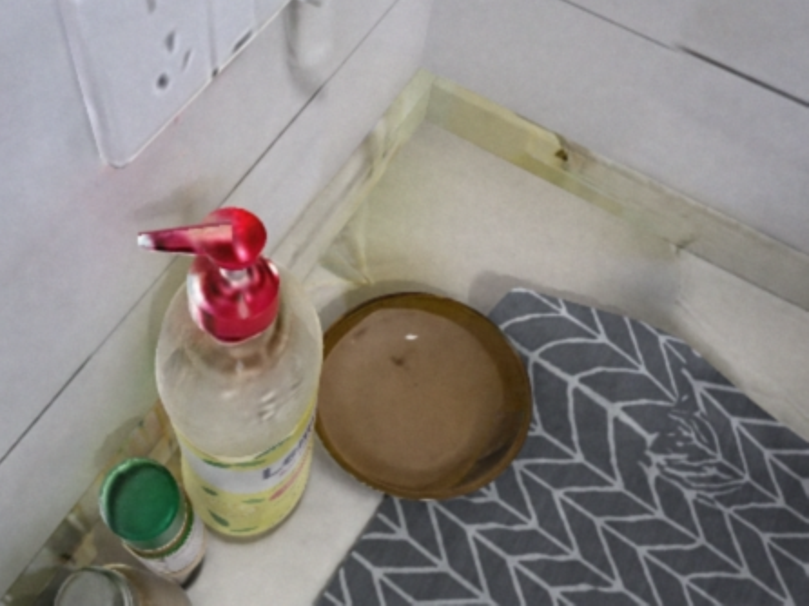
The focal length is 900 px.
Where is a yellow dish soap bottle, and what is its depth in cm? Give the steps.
Pixel: (258, 465)
Edge pixels: (170, 420), (319, 383)
Size in the image = √((319 − 170)² + (420 − 383)²) = 154 px
Real size ≈ 6.8 cm
Depth = focal length × real size ÷ size in the image = 900 × 6.8 ÷ 154 = 39.7 cm
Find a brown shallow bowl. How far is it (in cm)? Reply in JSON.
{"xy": [467, 420], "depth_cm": 58.5}
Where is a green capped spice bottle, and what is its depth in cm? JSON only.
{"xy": [171, 568], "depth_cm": 50.0}
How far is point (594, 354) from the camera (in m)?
0.57
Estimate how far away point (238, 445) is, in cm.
39.2
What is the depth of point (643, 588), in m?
0.54
